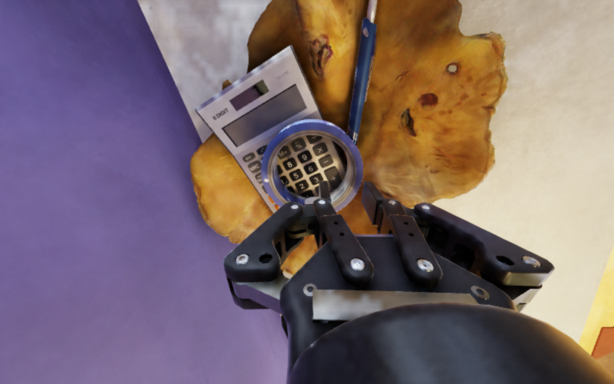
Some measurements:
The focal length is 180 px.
Of the point at [563, 202] and the point at [242, 314], the camera is farther from the point at [242, 314].
The estimated depth of the blue pen at [366, 27] from the camera is 0.141 m.
Going straight from the point at [285, 113] to the blue pen at [366, 27] covers 0.090 m.
Between the point at [217, 342] and the blue tape roll at [330, 132], the more distant from the lens is the point at [217, 342].
The point at [452, 255] lies at roughly 0.103 m from the camera.
Out of the point at [238, 239] and the point at [307, 17], closest to the camera is the point at [307, 17].
Between the blue tape roll at [330, 132] and the point at [238, 239], the distance is 0.170 m.
